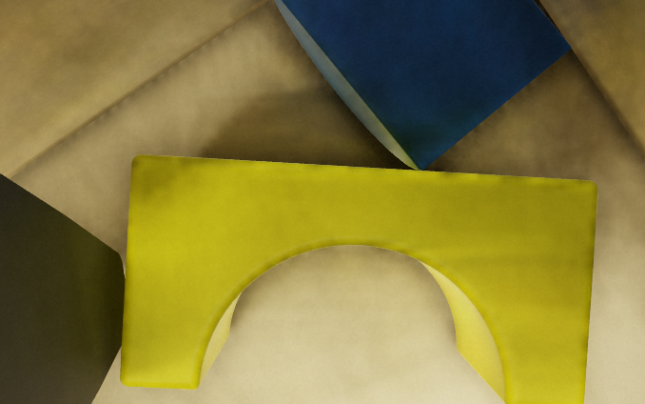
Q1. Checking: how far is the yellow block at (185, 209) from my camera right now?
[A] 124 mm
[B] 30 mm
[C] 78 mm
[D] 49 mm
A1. C

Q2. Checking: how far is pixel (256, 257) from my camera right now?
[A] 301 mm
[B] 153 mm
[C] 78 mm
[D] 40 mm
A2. C

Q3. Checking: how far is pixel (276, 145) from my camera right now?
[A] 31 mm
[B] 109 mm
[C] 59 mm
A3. B

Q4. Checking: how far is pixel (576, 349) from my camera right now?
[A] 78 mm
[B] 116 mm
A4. A

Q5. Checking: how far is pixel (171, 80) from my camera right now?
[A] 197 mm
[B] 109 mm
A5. B

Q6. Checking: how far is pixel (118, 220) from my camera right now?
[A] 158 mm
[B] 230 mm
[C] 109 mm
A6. C

